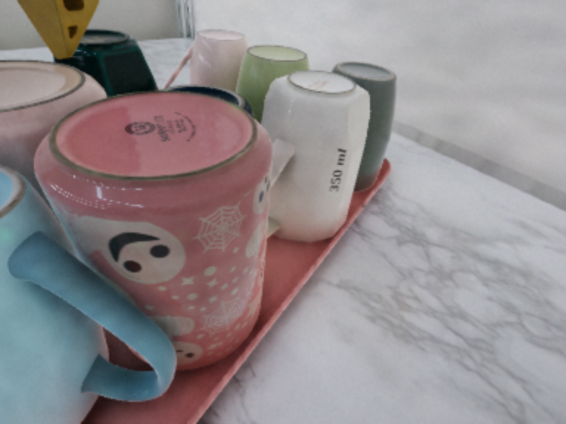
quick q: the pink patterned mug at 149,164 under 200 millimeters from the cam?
yep
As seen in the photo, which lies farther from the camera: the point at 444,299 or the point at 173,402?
the point at 444,299
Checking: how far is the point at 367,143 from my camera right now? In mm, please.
Its depth is about 260 millimeters.
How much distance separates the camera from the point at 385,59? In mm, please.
429 millimeters from the camera.
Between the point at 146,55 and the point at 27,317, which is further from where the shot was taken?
The point at 146,55 lies farther out.
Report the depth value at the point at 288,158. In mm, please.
Estimated at 187 millimeters.
